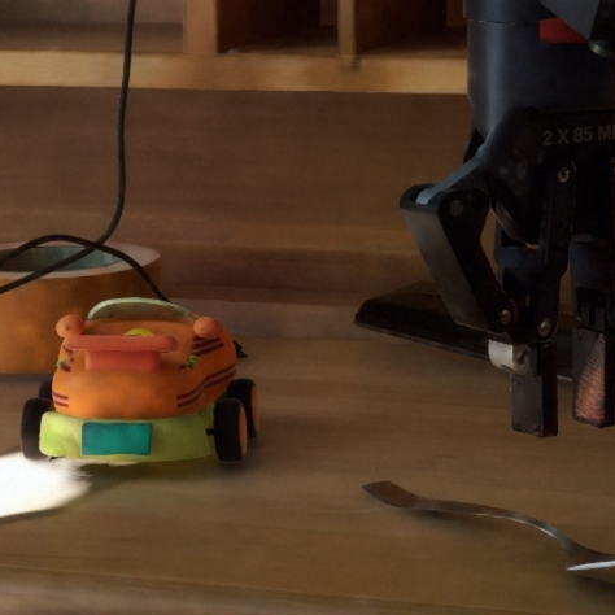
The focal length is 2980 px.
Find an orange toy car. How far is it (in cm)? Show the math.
Position in the image: (138, 361)
Opposite edges: (44, 379), (252, 380)
Size in pixels = sqrt((252 - 44)^2 + (380 - 379)^2) = 208 px
Real size: about 9.5 cm
Depth = focal length * real size / size in pixels = 2980 * 9.5 / 208 = 136.1 cm
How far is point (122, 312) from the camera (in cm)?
133.3
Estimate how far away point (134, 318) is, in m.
1.326
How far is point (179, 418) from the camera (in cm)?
127.2
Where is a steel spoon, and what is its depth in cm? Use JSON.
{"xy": [588, 558], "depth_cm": 112.2}
